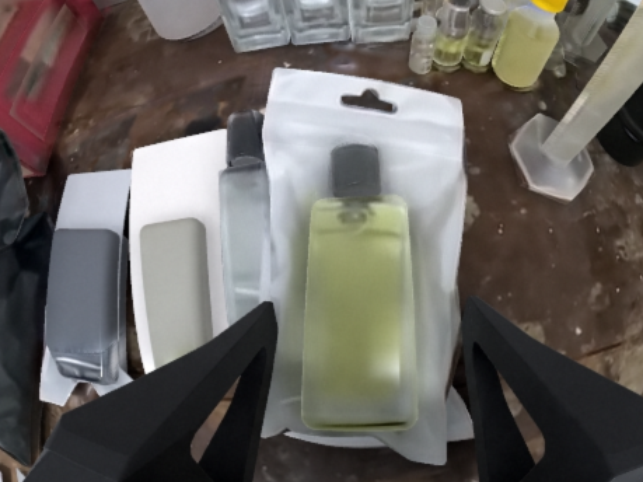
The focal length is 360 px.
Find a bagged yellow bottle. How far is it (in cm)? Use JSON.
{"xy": [381, 283], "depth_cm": 11.3}
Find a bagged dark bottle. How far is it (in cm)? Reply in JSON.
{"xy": [79, 264], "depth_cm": 14.2}
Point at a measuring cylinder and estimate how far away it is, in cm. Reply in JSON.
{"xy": [575, 38], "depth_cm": 19.9}
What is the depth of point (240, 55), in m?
0.21
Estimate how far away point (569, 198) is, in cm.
16.3
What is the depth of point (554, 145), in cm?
15.8
